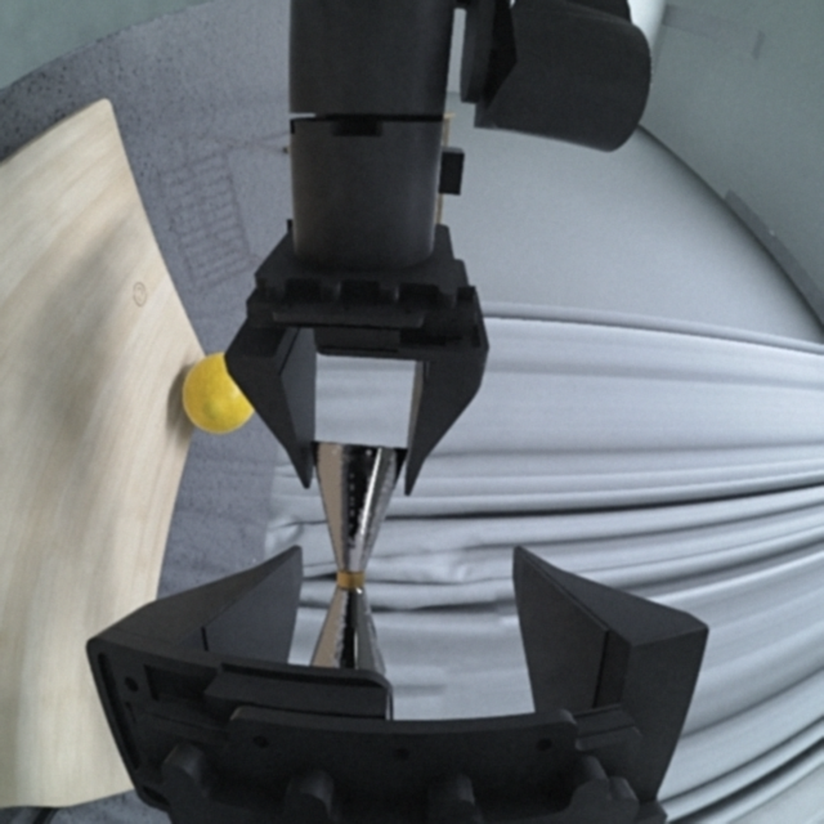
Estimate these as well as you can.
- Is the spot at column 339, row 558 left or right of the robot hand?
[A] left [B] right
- A
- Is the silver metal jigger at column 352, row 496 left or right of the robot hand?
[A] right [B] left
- B
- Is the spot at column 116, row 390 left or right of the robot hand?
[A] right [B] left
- B
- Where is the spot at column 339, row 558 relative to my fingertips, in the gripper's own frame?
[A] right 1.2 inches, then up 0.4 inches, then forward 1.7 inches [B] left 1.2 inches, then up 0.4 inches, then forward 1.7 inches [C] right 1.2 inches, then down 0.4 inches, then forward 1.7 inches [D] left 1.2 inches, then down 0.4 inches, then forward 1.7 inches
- D
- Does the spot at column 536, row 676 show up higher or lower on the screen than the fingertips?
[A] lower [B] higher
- A
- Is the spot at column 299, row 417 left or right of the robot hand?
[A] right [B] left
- B
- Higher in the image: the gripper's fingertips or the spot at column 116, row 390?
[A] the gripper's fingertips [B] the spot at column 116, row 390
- B
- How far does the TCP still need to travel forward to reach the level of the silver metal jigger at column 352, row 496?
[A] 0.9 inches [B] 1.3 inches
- B
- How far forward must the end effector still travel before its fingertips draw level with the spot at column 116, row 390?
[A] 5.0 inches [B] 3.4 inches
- B
